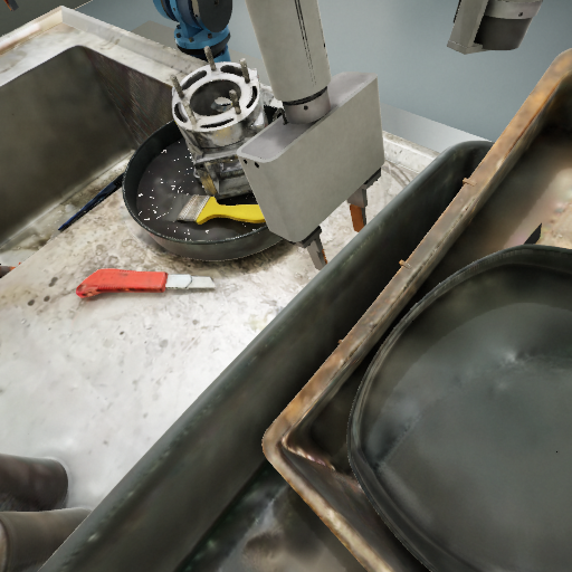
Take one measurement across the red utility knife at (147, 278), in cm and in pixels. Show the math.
Actual span ≈ 15.5 cm
Opposite edges: (79, 284), (199, 275)
Span in the image = √((199 - 79)² + (284 - 275)²) = 120 px
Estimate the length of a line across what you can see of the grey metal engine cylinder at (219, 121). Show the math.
Actual span ≈ 10.7 cm
Opposite edges: (180, 129), (264, 112)
Span in the image = √((264 - 180)² + (129 - 112)²) = 86 px
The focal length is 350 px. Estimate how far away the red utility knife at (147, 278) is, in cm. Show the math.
Depth = focal length · actual span / span in the image = 350 · 15.5 / 120 = 45.2 cm
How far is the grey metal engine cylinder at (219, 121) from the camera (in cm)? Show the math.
Depth = focal length · actual span / span in the image = 350 · 10.7 / 86 = 43.5 cm
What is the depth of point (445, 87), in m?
1.922
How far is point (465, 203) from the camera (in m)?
0.264
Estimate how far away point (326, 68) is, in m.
0.259
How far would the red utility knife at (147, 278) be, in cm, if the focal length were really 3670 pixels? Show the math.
Depth = focal length · actual span / span in the image = 3670 · 15.5 / 120 = 474.0 cm
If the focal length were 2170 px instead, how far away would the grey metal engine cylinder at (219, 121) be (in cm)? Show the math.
Depth = focal length · actual span / span in the image = 2170 · 10.7 / 86 = 270.0 cm
